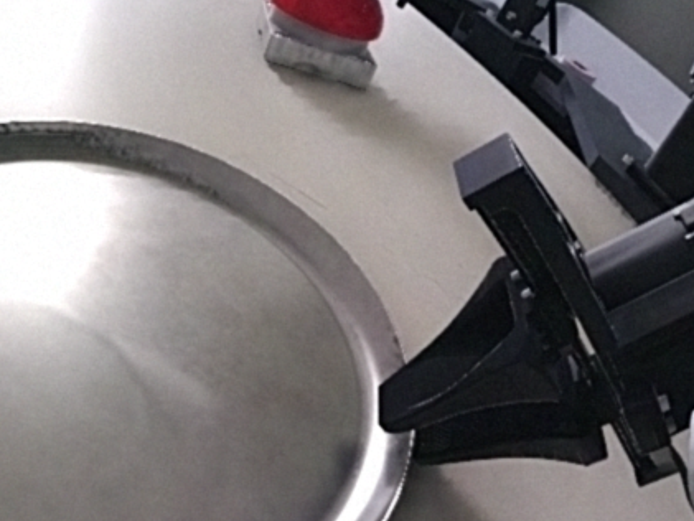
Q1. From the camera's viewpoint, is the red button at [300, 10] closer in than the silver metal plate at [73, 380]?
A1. no

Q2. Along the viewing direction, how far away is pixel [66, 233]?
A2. 284 mm

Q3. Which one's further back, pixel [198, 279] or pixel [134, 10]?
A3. pixel [134, 10]

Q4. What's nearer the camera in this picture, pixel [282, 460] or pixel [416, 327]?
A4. pixel [282, 460]

